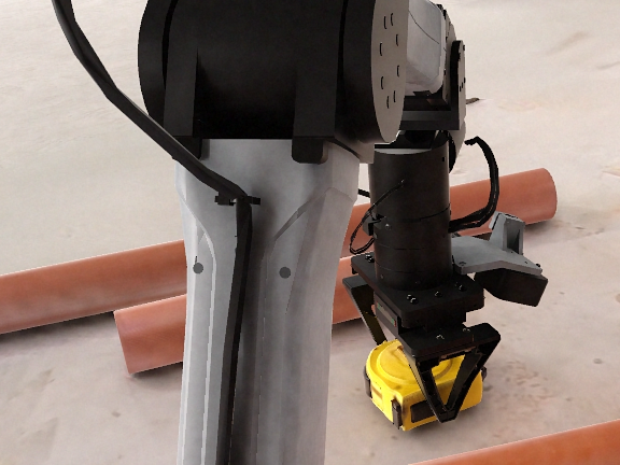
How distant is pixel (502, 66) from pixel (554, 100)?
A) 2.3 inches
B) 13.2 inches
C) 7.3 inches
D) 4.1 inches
C) 7.3 inches
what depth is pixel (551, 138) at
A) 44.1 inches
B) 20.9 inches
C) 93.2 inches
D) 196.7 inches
A) 44.1 inches
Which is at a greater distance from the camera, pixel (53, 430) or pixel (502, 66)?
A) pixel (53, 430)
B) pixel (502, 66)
B) pixel (502, 66)
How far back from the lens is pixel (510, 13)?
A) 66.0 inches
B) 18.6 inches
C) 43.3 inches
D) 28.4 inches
A) 66.0 inches
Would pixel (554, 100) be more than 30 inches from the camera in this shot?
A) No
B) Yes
B) Yes
